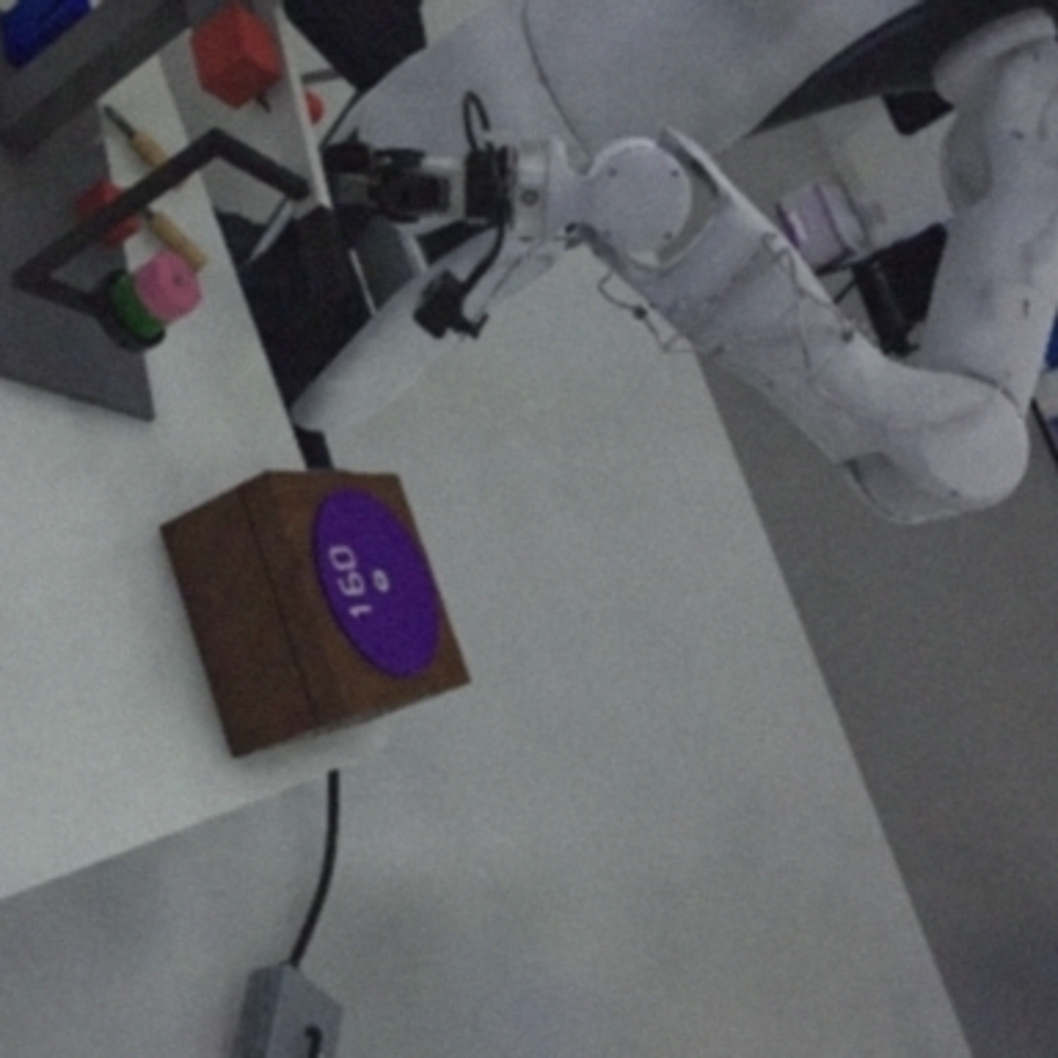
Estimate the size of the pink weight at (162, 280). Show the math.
Actual span ≈ 4.0 cm
Edge pixels: (148, 261), (187, 313)
Span in the image = √((187 - 148)² + (313 - 261)²) = 65 px
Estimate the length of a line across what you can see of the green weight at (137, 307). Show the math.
Actual span ≈ 4.0 cm
Edge pixels: (121, 280), (153, 335)
Span in the image = √((153 - 121)² + (335 - 280)²) = 64 px
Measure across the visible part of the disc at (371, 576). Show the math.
Actual span ≈ 14.0 cm
Edge pixels: (330, 493), (420, 672)
Span in the image = √((420 - 330)² + (672 - 493)²) = 200 px
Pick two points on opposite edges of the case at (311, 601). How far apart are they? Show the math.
Actual span ≈ 17.9 cm
Edge pixels: (268, 471), (353, 724)
Span in the image = √((353 - 268)² + (724 - 471)²) = 267 px
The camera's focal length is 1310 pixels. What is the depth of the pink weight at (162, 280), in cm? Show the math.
Distance = focal length × actual span / span in the image = 1310 × 4.0 / 65 = 80.6 cm
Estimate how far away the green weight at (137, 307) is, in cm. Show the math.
Distance = focal length × actual span / span in the image = 1310 × 4.0 / 64 = 81.9 cm
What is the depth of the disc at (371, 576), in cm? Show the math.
Distance = focal length × actual span / span in the image = 1310 × 14.0 / 200 = 91.7 cm
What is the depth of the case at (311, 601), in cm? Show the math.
Distance = focal length × actual span / span in the image = 1310 × 17.9 / 267 = 87.8 cm
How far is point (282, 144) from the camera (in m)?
0.796
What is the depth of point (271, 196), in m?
2.750
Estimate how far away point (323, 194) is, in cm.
77.8
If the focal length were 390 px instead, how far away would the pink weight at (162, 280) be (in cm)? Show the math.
Distance = focal length × actual span / span in the image = 390 × 4.0 / 65 = 24.0 cm
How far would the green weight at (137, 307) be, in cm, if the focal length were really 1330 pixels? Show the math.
Distance = focal length × actual span / span in the image = 1330 × 4.0 / 64 = 83.1 cm
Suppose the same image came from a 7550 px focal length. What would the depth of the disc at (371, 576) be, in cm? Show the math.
Distance = focal length × actual span / span in the image = 7550 × 14.0 / 200 = 528.5 cm
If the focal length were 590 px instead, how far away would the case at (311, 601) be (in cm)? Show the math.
Distance = focal length × actual span / span in the image = 590 × 17.9 / 267 = 39.6 cm
